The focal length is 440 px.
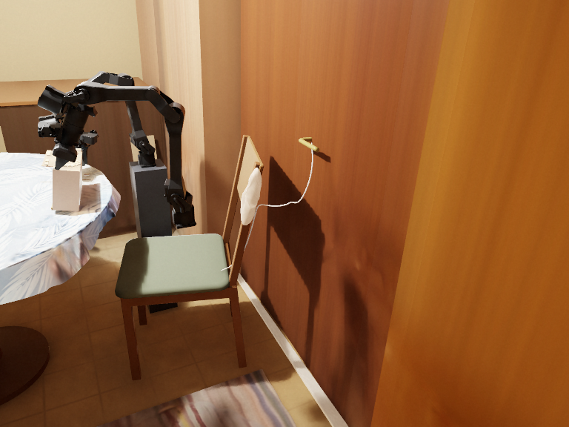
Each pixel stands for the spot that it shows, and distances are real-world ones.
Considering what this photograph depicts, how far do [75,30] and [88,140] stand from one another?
158.7 centimetres

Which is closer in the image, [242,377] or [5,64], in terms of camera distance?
[242,377]

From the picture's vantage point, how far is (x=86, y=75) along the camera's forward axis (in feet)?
9.99

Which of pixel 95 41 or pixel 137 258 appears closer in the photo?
pixel 137 258

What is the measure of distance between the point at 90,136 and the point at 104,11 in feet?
5.33

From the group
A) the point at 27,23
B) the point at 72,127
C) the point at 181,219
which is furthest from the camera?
the point at 27,23

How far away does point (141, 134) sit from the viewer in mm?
1894

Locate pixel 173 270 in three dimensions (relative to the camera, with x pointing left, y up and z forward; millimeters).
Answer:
(441, -229, 1766)

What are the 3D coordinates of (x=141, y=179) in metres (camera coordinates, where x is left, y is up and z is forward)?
(0.625, 0.147, 1.934)

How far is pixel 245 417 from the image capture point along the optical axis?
1700 millimetres

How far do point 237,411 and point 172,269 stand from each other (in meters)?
0.61

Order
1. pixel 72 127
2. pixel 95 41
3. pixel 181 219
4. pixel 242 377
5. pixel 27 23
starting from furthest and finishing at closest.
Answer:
pixel 95 41 > pixel 27 23 > pixel 242 377 > pixel 181 219 > pixel 72 127

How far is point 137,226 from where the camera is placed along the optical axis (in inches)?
83.41

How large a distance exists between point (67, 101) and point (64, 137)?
0.359ft

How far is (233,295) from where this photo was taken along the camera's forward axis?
69.35 inches

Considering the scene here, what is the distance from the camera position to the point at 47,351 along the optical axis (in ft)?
6.35

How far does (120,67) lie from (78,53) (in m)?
0.28

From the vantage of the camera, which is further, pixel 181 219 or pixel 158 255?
pixel 158 255

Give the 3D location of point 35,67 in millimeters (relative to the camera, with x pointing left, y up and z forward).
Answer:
(1624, 953, 2889)

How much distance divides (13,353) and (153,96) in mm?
1355

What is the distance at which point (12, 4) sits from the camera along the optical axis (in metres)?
2.70

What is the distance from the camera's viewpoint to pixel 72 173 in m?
1.48

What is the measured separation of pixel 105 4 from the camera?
2.93 meters
